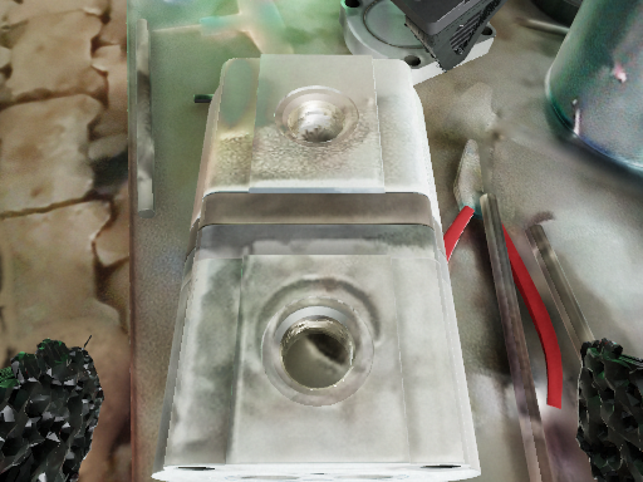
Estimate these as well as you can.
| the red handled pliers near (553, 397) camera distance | 20.6 centimeters. |
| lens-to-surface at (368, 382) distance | 12.4 centimeters. |
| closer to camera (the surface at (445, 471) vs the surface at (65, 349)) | The surface at (65, 349). |
